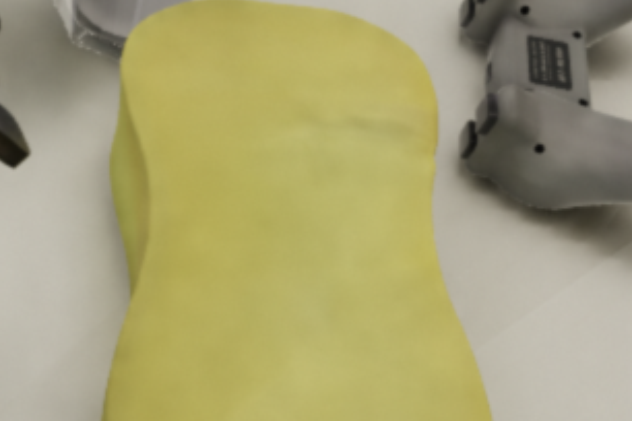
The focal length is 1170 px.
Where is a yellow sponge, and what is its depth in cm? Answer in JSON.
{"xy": [290, 215], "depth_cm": 39.8}
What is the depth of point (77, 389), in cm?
42.8
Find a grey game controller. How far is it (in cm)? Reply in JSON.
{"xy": [548, 108], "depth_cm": 49.5}
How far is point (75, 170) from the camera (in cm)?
48.5
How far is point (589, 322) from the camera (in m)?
0.479
